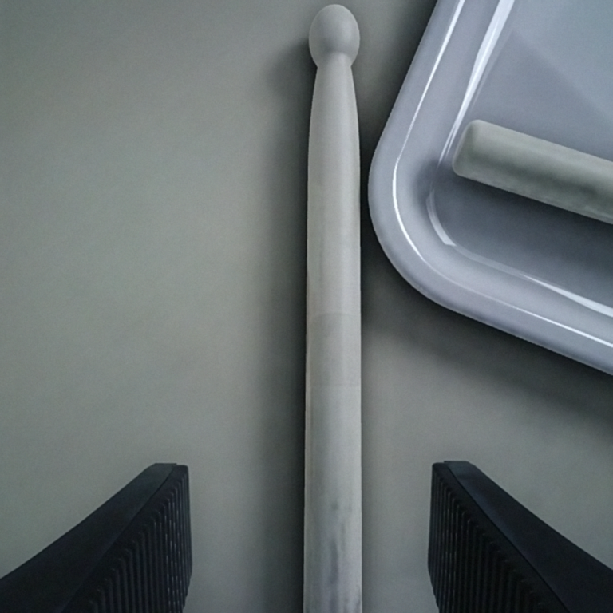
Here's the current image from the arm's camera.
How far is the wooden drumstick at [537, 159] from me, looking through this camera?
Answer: approximately 13.8 cm
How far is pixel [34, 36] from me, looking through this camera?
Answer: approximately 16.4 cm
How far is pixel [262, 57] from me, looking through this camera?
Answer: approximately 16.4 cm
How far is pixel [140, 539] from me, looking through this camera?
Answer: approximately 7.3 cm
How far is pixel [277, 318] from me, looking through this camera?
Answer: approximately 15.2 cm
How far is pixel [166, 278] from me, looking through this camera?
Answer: approximately 15.3 cm
